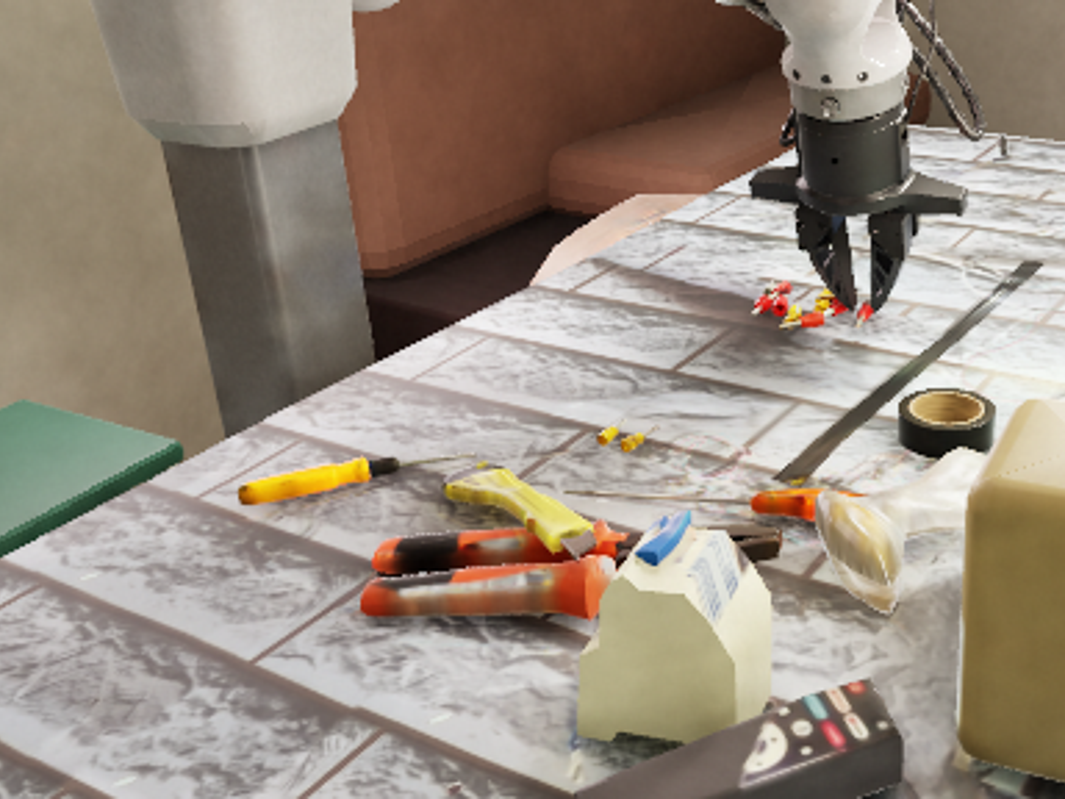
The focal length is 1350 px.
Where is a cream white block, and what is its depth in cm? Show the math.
Pixel: (686, 611)
Edge pixels: (672, 740), (680, 510)
Apparent size = sqrt((680 - 672)^2 + (740 - 510)^2) = 230 px
Real size: about 9.5 cm
Depth = focal length * real size / apparent size = 1350 * 9.5 / 230 = 55.8 cm
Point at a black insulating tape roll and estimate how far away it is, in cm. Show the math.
Pixel: (919, 423)
Edge pixels: (899, 424), (994, 424)
Apparent size = 994 - 899 = 95 px
Real size: about 5.4 cm
Depth = focal length * real size / apparent size = 1350 * 5.4 / 95 = 76.7 cm
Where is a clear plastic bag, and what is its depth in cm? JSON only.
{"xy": [930, 506], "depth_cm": 69.6}
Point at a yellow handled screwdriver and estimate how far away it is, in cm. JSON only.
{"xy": [298, 481], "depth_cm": 76.7}
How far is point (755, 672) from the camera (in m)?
0.565
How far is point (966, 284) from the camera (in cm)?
103.0
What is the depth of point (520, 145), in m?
2.671
